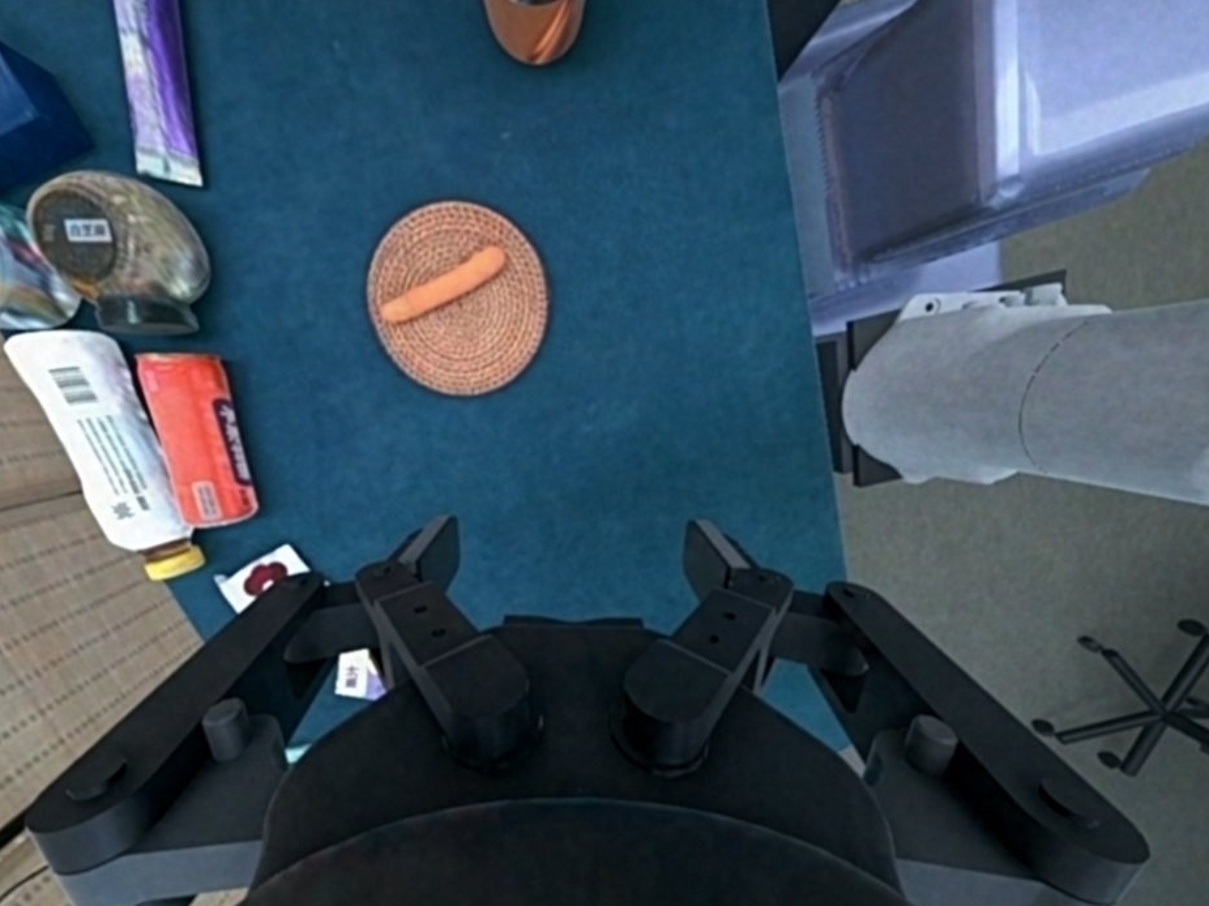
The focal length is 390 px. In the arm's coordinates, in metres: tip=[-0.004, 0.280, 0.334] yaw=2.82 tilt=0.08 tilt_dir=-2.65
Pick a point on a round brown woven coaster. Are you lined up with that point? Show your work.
Round brown woven coaster: at (481, 323)
Where the gripper would land: (556, 442)
Gap right in the image: about -0.071 m
Gap up in the image: about 0.112 m
Image right, in the arm's axes = (cos(yaw), sin(yaw)) = (cos(2.82), sin(2.82)) = (-0.949, 0.316)
Image up, in the arm's axes = (-sin(yaw), cos(yaw)) = (-0.316, -0.949)
Move = gap right * image right + gap up * image up = -0.071 * (-0.949, 0.316) + 0.112 * (-0.316, -0.949) = (0.032, -0.129) m
New position = tip + move = (-0.004, 0.280) + (0.032, -0.129) = (0.028, 0.151) m
Length of the move = sqrt(0.032^2 + (-0.129)^2) = 0.133 m
Lined up (within 0.02 m)? 0.133 >= 0.02, so no
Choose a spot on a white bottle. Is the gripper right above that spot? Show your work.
White bottle: at (64, 376)
Where the gripper would land: (556, 442)
Gap right in the image: about -0.396 m
Gap up in the image: about 0.059 m
Image right, in the arm's axes = (cos(yaw), sin(yaw)) = (cos(2.82), sin(2.82)) = (-0.949, 0.316)
Image up, in the arm's axes = (-sin(yaw), cos(yaw)) = (-0.316, -0.949)
Move = gap right * image right + gap up * image up = -0.396 * (-0.949, 0.316) + 0.059 * (-0.316, -0.949) = (0.357, -0.181) m
New position = tip + move = (-0.004, 0.280) + (0.357, -0.181) = (0.353, 0.099) m
Length of the move = sqrt(0.357^2 + (-0.181)^2) = 0.400 m
Lined up (within 0.02 m)? 0.400 >= 0.02, so no
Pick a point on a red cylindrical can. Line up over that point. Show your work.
Red cylindrical can: at (197, 419)
Where the gripper would land: (556, 442)
Gap right in the image: about -0.307 m
Gap up in the image: about 0.024 m
Image right, in the arm's axes = (cos(yaw), sin(yaw)) = (cos(2.82), sin(2.82)) = (-0.949, 0.316)
Image up, in the arm's axes = (-sin(yaw), cos(yaw)) = (-0.316, -0.949)
Move = gap right * image right + gap up * image up = -0.307 * (-0.949, 0.316) + 0.024 * (-0.316, -0.949) = (0.284, -0.120) m
New position = tip + move = (-0.004, 0.280) + (0.284, -0.120) = (0.280, 0.160) m
Length of the move = sqrt(0.284^2 + (-0.120)^2) = 0.308 m
Lined up already (within 0.02 m)? 0.308 >= 0.02, so no
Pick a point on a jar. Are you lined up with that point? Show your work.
Jar: at (109, 243)
Where the gripper would land: (556, 442)
Gap right in the image: about -0.326 m
Gap up in the image: about 0.152 m
Image right, in the arm's axes = (cos(yaw), sin(yaw)) = (cos(2.82), sin(2.82)) = (-0.949, 0.316)
Image up, in the arm's axes = (-sin(yaw), cos(yaw)) = (-0.316, -0.949)
Move = gap right * image right + gap up * image up = -0.326 * (-0.949, 0.316) + 0.152 * (-0.316, -0.949) = (0.261, -0.247) m
New position = tip + move = (-0.004, 0.280) + (0.261, -0.247) = (0.257, 0.033) m
Length of the move = sqrt(0.261^2 + (-0.247)^2) = 0.359 m
Lined up (within 0.02 m)? 0.359 >= 0.02, so no
